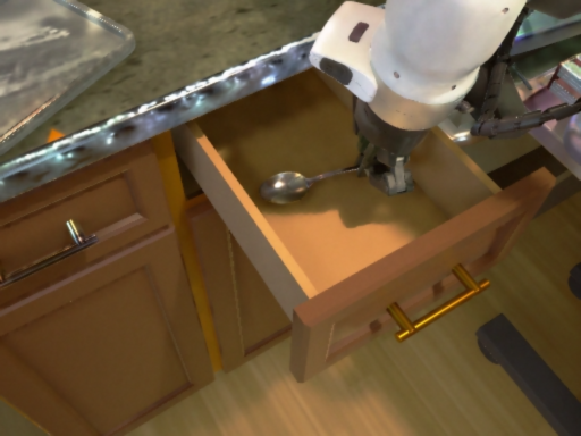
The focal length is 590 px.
By how much does the camera's distance to the spot at pixel <376, 405> exceed its distance to the metal spoon @ <274, 187> in meters? 0.61
Is the spot at pixel <158, 57> located more distant from the camera compared to the spot at pixel <508, 372>? Write 1 for yes and 0 for no. 0
how far away is the spot at pixel <293, 55> from the camera in this shot
(Unit: meters) 0.56
Need depth of the spot at pixel <277, 380> from the camera. (Unit: meters) 1.31
the spot at pixel <529, 320> further than 0.87 m from cam
Write 1 for yes and 0 for no. 1
What's the camera's distance to the spot at pixel <426, 363> in meters? 1.34
Can you estimate how far the spot at pixel <158, 57> is from the metal spoon @ <274, 187> in meters? 0.20
